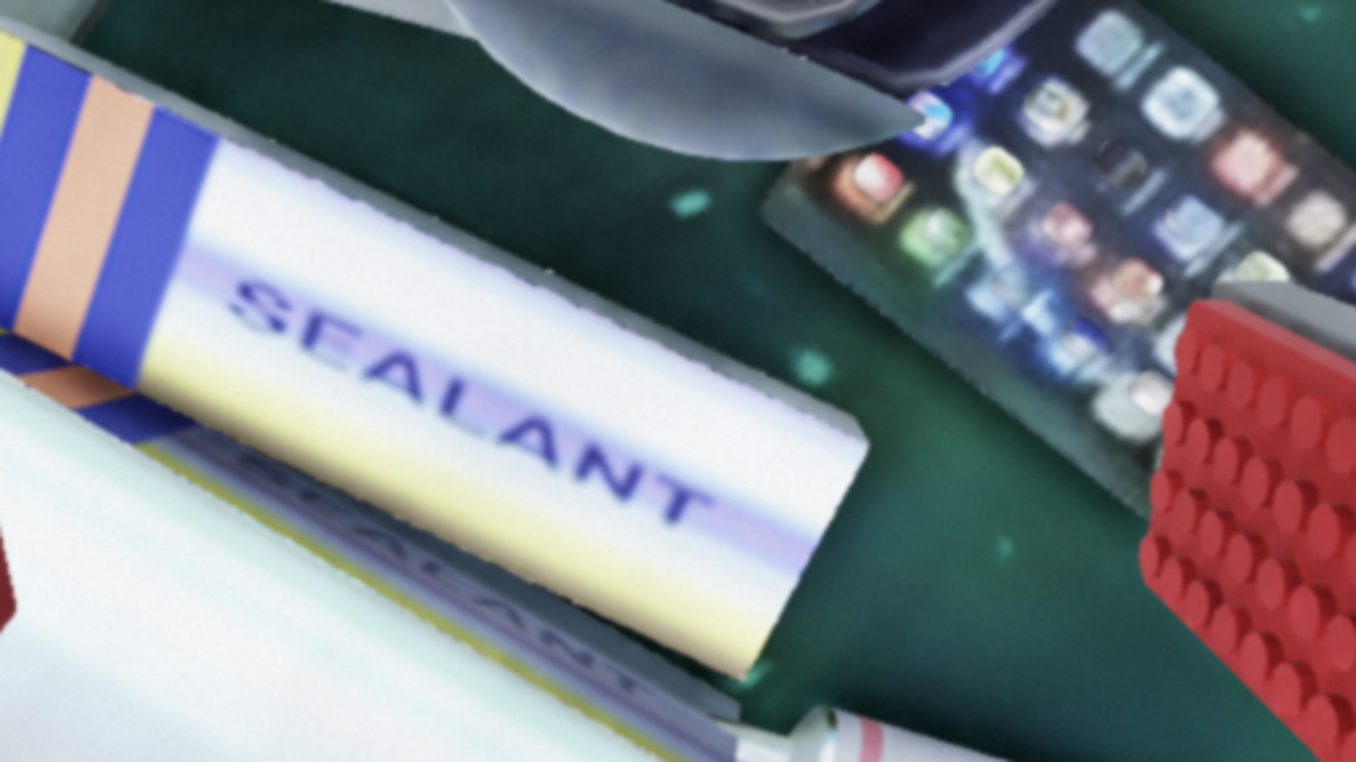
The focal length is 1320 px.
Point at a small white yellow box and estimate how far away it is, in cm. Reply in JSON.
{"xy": [589, 413], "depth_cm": 27.8}
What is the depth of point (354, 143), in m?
0.312
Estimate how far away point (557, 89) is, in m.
0.172
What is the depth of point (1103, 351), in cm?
28.3
